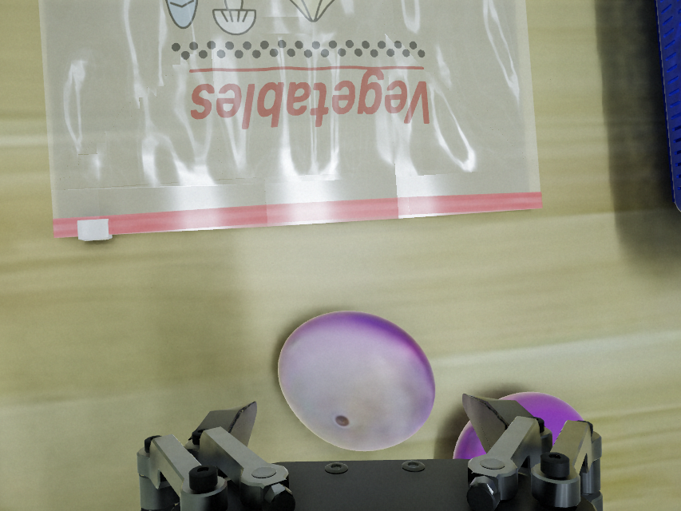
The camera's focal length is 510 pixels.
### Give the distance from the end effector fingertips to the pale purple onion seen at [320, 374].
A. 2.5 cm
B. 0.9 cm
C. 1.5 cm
A

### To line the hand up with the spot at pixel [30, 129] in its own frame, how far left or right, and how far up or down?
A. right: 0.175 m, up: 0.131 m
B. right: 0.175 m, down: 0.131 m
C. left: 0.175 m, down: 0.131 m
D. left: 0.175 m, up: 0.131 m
D

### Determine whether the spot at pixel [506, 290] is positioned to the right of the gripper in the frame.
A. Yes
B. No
A

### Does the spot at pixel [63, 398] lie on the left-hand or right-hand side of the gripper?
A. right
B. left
B

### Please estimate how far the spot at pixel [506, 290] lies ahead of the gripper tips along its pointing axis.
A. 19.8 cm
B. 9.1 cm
B

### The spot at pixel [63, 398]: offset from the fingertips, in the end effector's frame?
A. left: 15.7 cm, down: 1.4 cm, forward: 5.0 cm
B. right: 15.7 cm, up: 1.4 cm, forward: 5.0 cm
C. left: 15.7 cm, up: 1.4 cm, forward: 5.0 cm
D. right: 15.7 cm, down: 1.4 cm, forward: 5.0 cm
A

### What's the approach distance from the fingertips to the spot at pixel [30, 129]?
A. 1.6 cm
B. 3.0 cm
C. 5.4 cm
C

